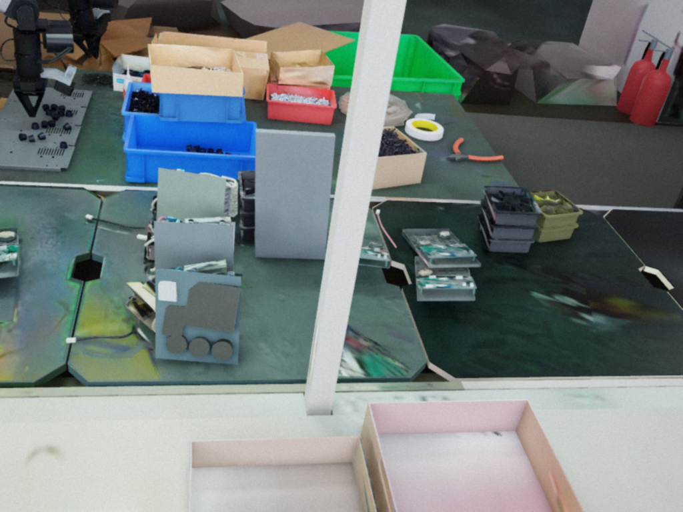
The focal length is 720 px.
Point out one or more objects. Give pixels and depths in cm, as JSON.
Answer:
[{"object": "grey rectangular panel", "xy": [289, 172], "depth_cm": 135.0}, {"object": "green circuit board", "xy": [431, 252], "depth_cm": 148.1}]

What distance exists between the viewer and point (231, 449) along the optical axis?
1.01 meters

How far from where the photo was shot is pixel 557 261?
1614mm

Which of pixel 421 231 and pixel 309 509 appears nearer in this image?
pixel 309 509

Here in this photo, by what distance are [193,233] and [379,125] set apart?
50.3 cm

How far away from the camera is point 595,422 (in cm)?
121.6

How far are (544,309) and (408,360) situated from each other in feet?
1.16

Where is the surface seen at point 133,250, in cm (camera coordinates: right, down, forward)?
(-41.3, -1.1, 142.8)

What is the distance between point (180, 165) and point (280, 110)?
1.570 ft

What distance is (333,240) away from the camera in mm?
968

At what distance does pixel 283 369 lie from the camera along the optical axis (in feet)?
3.96

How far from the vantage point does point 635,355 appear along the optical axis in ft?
4.50

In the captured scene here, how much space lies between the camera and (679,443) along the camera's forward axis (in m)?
1.20

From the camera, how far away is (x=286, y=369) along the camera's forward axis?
1.21 metres

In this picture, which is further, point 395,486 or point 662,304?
point 662,304

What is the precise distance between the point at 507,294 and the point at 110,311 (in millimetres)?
777

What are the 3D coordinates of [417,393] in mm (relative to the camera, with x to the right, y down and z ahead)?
(129, 232, 1214)

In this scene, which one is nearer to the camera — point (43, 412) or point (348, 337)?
point (43, 412)
